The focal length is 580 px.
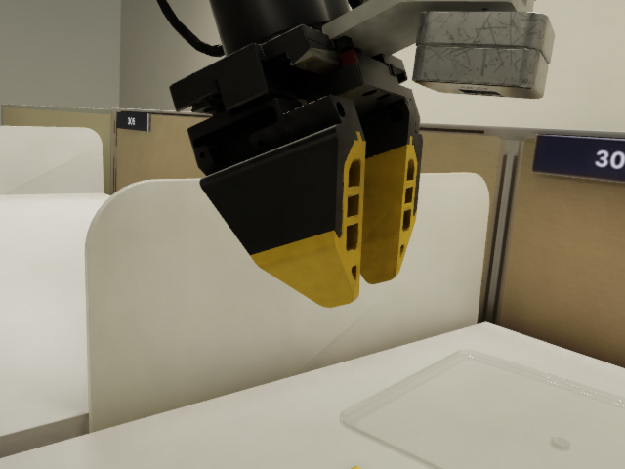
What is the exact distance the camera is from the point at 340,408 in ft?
1.76

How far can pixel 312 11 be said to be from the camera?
22.3 centimetres

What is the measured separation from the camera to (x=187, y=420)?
0.50m

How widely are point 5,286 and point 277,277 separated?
0.73 metres

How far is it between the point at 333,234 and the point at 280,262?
0.079ft

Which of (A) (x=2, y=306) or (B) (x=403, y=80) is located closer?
(B) (x=403, y=80)

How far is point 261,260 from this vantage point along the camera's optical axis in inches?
8.31

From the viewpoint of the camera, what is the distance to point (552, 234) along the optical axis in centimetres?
77.9

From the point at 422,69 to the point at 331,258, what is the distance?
72mm

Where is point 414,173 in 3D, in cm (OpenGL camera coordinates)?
(4.8, 2.9, -27.3)

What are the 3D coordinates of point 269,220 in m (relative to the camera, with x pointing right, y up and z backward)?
(-0.016, 0.005, -0.207)

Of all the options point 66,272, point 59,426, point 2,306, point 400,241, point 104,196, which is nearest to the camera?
point 400,241

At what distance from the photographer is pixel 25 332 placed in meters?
0.65

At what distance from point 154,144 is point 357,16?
1.53m

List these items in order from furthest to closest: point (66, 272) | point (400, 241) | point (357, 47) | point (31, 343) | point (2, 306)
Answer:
point (66, 272), point (2, 306), point (31, 343), point (400, 241), point (357, 47)

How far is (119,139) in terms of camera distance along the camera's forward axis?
1837 millimetres

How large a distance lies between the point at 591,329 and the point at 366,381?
338 millimetres

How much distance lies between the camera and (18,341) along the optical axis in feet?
2.04

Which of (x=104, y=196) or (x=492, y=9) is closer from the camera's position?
(x=492, y=9)

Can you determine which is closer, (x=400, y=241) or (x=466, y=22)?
(x=466, y=22)

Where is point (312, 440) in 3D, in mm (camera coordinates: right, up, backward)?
(0, -170, -479)

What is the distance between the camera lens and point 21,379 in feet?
1.76

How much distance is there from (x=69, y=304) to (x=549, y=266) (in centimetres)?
64.0
